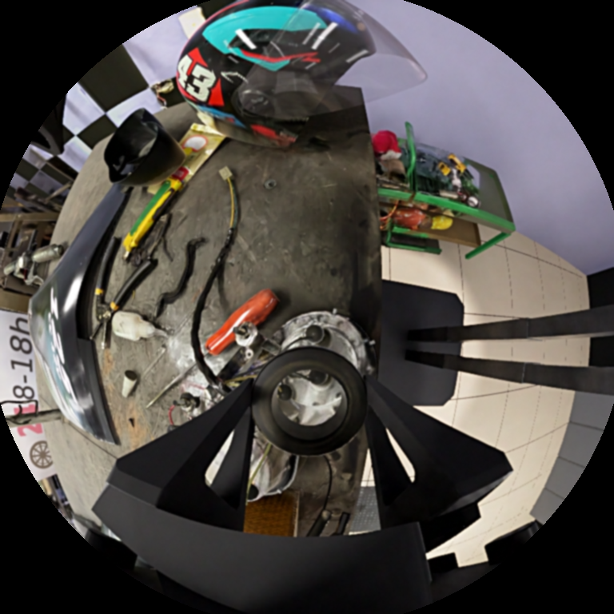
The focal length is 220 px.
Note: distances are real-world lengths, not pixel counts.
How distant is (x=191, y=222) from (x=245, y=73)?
200 mm

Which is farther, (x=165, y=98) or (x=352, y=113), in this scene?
(x=165, y=98)

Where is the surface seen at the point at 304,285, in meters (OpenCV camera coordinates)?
(-0.003, -0.023, 0.239)

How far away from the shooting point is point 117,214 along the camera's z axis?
27.2cm

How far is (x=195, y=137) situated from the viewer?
0.898 feet

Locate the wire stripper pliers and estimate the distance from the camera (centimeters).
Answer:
(106, 313), 23.5 centimeters

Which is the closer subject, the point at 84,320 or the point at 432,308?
the point at 84,320

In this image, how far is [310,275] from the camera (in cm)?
24.0

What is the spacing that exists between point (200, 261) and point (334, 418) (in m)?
0.236

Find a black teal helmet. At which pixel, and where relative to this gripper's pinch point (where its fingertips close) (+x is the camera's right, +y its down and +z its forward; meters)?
(261,81), offset (-0.044, -0.255, 0.026)

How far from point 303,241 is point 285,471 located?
0.238 metres

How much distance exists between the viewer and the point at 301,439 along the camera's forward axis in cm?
9.0

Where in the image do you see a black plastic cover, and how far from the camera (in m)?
[137, 141], 0.260 m

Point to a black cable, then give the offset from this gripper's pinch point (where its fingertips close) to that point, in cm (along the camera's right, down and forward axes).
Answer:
(214, 379), offset (-7.0, 1.5, 4.6)

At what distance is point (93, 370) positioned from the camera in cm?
22.9

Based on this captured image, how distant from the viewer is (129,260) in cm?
25.6

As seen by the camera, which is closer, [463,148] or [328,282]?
[328,282]

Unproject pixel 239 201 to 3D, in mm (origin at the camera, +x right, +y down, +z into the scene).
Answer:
(-88, -137, 258)

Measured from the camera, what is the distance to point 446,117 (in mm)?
661

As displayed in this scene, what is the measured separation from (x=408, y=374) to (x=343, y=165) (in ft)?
3.210

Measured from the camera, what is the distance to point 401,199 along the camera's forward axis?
0.812 meters

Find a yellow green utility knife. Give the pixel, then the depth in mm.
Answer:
[130, 239], 243 mm

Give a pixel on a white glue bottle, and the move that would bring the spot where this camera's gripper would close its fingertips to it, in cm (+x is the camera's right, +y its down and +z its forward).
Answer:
(135,326), offset (-21.9, -1.4, 11.8)
